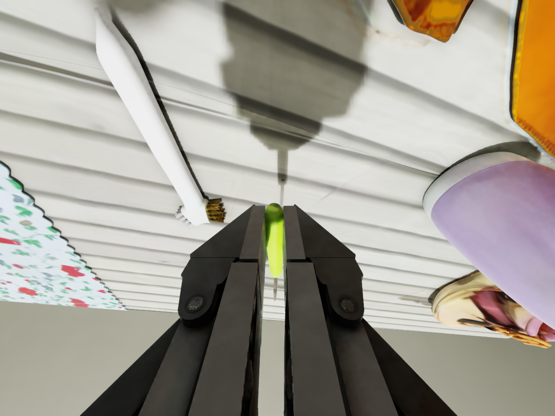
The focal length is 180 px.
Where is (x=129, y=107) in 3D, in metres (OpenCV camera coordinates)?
(-0.097, -0.066, 0.122)

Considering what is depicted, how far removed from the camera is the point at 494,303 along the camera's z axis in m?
0.275

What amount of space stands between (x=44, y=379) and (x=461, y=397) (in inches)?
88.80

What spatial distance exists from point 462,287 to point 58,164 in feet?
1.837

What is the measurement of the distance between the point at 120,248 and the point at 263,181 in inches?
9.29

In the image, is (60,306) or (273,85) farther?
(60,306)

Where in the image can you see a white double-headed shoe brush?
(153, 120)

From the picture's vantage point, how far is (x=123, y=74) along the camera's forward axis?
0.109 metres

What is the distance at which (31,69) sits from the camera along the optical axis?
0.398 ft

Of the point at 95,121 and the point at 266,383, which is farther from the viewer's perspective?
the point at 266,383

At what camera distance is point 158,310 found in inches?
16.84

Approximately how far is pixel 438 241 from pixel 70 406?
5.086 feet

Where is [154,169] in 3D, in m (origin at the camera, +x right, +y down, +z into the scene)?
(-0.115, -0.036, 0.173)

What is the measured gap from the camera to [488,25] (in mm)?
108

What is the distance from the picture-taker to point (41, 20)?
107 mm

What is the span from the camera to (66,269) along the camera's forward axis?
293mm

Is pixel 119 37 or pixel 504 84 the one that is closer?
pixel 119 37

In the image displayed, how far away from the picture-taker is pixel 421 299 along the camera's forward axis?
387mm
